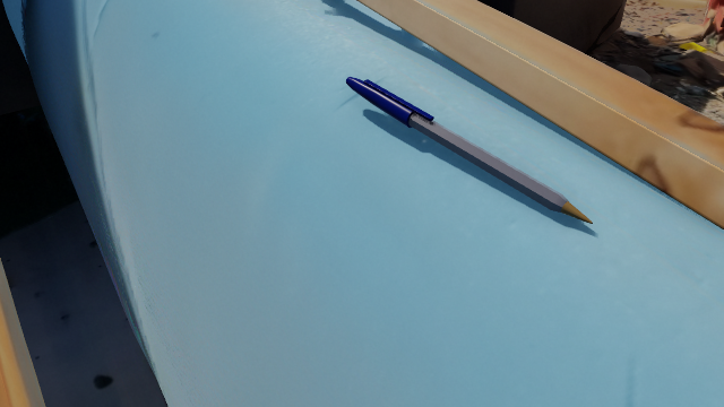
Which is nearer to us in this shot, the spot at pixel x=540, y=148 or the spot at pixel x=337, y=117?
the spot at pixel x=540, y=148
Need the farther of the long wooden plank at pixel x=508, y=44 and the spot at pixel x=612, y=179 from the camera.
the long wooden plank at pixel x=508, y=44
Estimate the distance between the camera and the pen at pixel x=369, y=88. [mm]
approximately 292 millimetres
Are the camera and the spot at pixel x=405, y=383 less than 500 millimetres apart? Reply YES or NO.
YES
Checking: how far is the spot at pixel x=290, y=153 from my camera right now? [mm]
approximately 313 millimetres
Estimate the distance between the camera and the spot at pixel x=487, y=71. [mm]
approximately 303 millimetres
